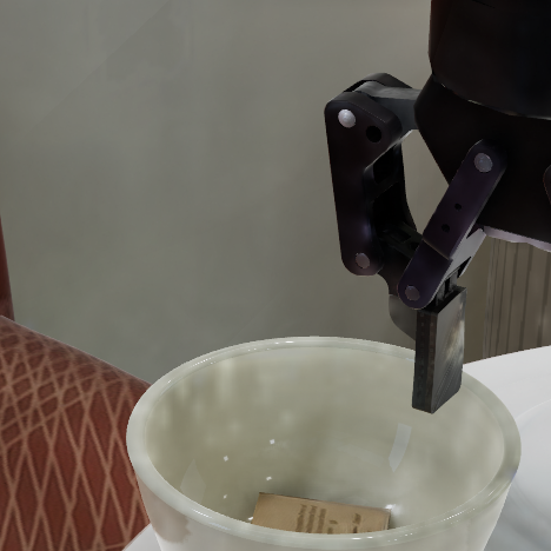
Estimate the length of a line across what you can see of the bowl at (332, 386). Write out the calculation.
True span ≈ 11.9 cm
Opposite edges: (140, 492), (507, 492)
Span in the image = 507 − 140 = 367 px
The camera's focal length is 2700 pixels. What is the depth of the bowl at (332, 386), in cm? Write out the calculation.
Depth = focal length × true span ÷ span in the image = 2700 × 11.9 ÷ 367 = 87.5 cm
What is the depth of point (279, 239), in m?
2.101
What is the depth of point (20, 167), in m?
1.875
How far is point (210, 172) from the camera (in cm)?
201.4
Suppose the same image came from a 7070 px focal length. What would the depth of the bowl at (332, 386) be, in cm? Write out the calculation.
Depth = focal length × true span ÷ span in the image = 7070 × 11.9 ÷ 367 = 229.2 cm
